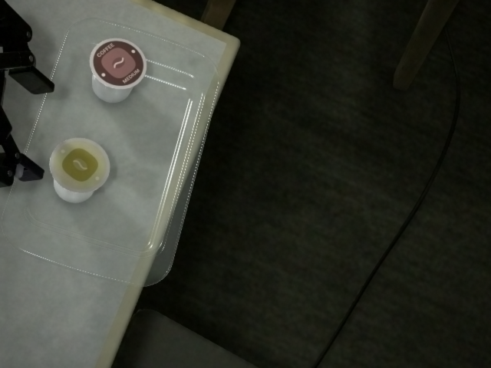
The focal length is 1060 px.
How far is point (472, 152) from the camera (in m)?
1.96
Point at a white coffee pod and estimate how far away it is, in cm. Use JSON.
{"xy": [74, 169], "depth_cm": 88.8}
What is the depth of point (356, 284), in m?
1.80
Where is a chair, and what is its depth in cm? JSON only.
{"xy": [414, 56], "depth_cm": 185.5}
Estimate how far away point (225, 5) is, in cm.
173.3
